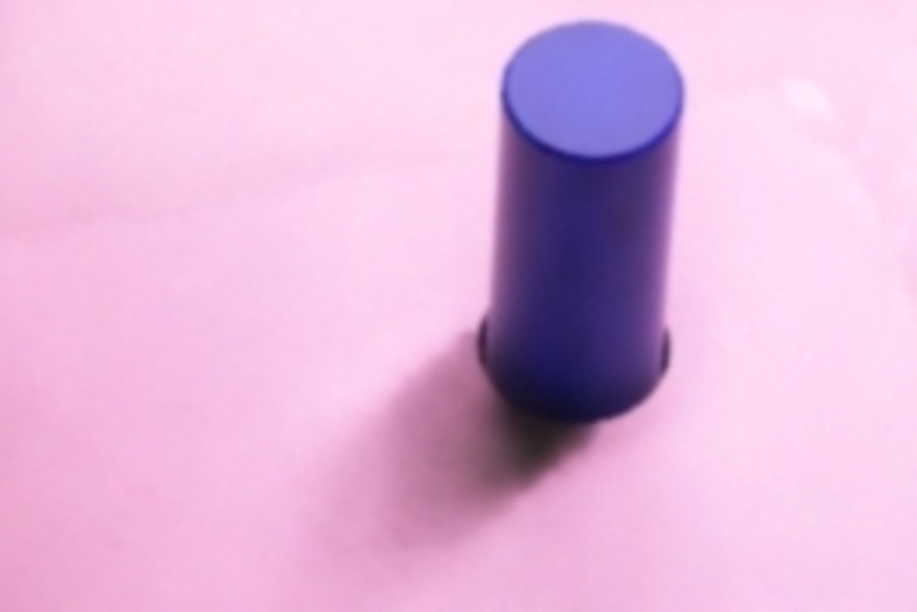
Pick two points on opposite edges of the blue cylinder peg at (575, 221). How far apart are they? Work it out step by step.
Actual size ≈ 1.5 cm
Edge pixels: (493, 216), (671, 228)
Size in the image = sqrt((671 - 493)^2 + (228 - 216)^2) = 178 px
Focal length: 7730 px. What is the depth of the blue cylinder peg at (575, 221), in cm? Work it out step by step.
Depth = focal length * actual size / size in the image = 7730 * 1.5 / 178 = 65.1 cm
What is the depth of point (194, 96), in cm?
71.5
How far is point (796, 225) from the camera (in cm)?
69.3
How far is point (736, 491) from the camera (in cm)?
67.4
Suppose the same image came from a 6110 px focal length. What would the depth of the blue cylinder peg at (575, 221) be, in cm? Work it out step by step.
Depth = focal length * actual size / size in the image = 6110 * 1.5 / 178 = 51.5 cm
